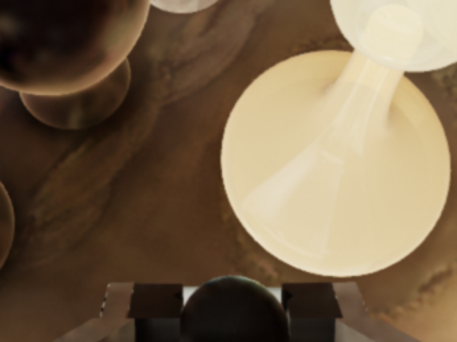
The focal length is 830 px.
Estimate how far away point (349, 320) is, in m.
0.147
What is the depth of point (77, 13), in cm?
20.7
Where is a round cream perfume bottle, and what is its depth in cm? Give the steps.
Pixel: (373, 178)
Endpoints: (272, 67), (400, 260)
Span in pixels = √((400 - 272)² + (260 - 67)²) = 232 px
Physical span ≈ 7.2 cm
Depth = focal length · physical span / span in pixels = 830 · 7.2 / 232 = 25.8 cm
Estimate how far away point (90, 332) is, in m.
0.142
